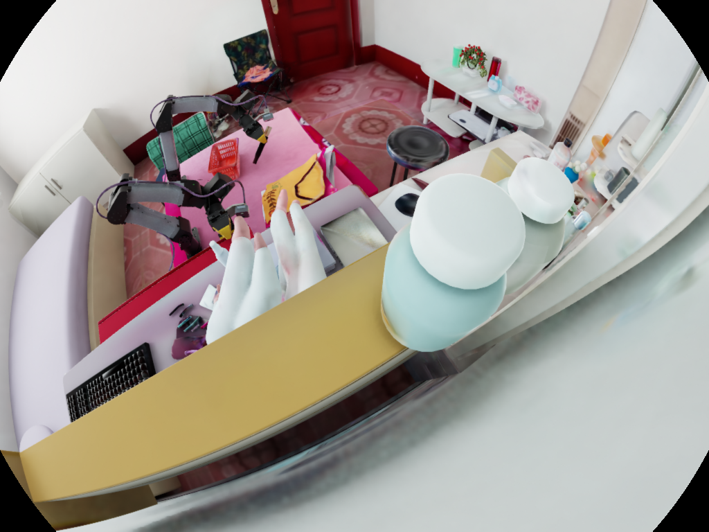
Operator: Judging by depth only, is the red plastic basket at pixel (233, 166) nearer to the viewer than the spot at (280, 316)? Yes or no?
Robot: No
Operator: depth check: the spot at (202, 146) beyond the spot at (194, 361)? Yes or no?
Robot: Yes
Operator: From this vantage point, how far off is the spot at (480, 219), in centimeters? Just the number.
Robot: 11.7
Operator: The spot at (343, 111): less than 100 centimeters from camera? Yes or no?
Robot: No
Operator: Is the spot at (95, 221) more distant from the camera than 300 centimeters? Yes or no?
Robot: No
